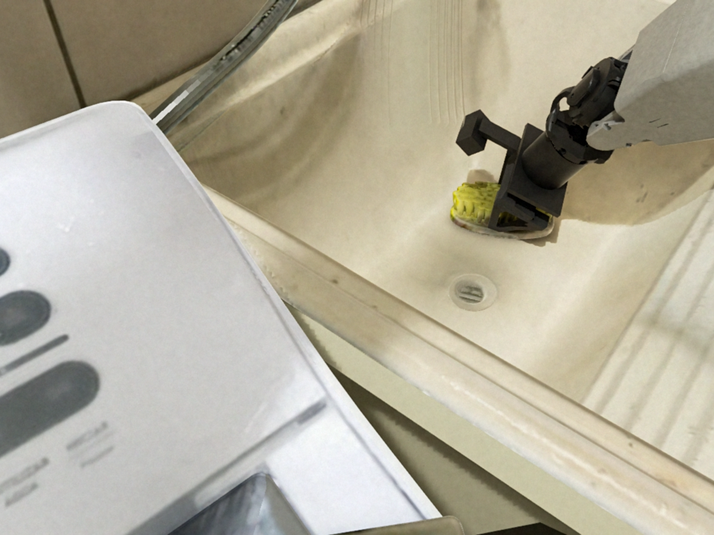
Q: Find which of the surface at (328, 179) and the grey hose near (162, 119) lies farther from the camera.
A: the surface at (328, 179)
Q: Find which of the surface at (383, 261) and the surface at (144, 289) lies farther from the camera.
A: the surface at (383, 261)
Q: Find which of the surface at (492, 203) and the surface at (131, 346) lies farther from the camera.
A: the surface at (492, 203)
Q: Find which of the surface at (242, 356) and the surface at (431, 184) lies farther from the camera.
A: the surface at (431, 184)
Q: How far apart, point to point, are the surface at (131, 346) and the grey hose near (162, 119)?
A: roughly 9.3 inches
